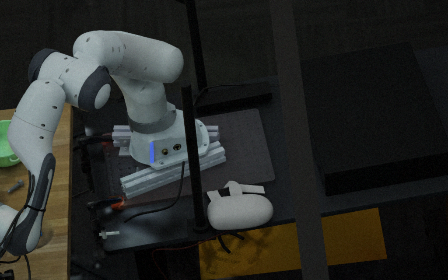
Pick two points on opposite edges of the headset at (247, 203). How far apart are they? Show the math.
Physical span: about 16.9 cm
Edge pixels: (207, 206), (270, 202)
Span in pixels = sqrt((270 - 207)^2 + (206 - 202)^2) = 63 px
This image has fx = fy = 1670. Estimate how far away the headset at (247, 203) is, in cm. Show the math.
Depth = focal length * physical span / span in pixels = 1670 * 16.9 / 63 = 448.0 cm
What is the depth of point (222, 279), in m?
5.376
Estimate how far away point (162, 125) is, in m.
4.515
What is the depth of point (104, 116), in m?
4.854
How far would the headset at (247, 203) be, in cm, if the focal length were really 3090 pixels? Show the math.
Depth = focal length * physical span / span in pixels = 3090 * 16.9 / 63 = 828.9 cm
